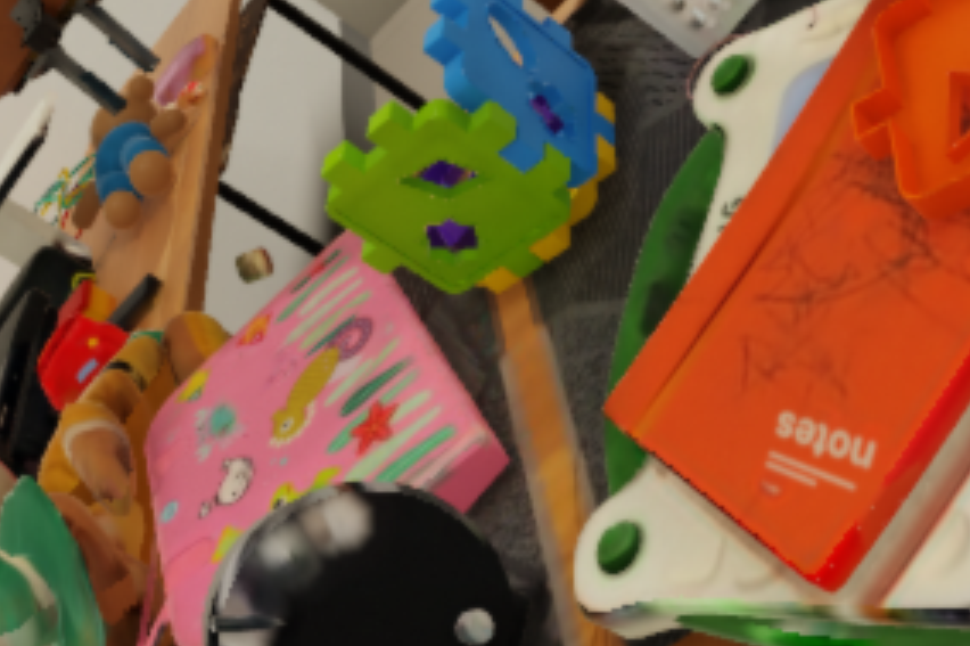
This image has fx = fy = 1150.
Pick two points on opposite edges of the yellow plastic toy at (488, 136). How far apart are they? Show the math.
Physical size: about 15.8 cm
Endpoints: (405, 266), (559, 26)
Apparent size = sqrt((559 - 405)^2 + (266 - 26)^2) = 285 px
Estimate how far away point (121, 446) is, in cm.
71.4
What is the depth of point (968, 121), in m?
0.350
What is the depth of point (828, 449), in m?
0.333
